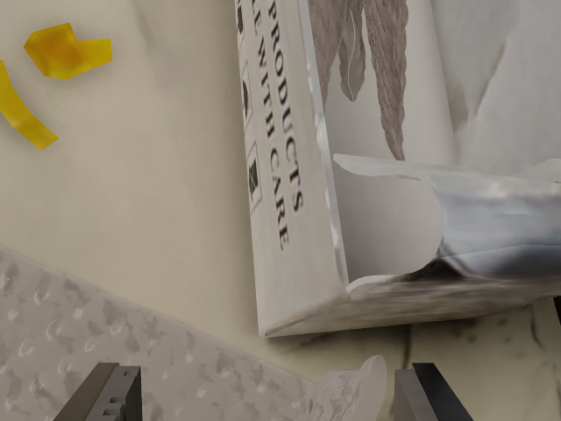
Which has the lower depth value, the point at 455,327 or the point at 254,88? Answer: That's the point at 254,88.
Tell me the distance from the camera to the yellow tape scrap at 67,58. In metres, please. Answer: Depth: 0.270 m.
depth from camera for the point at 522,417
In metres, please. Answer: The camera is 0.287 m from the point at 522,417.
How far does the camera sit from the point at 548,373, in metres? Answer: Around 0.296 m.
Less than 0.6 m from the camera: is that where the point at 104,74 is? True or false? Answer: True.
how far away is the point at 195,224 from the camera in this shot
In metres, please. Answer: It's roughly 0.272 m from the lens.
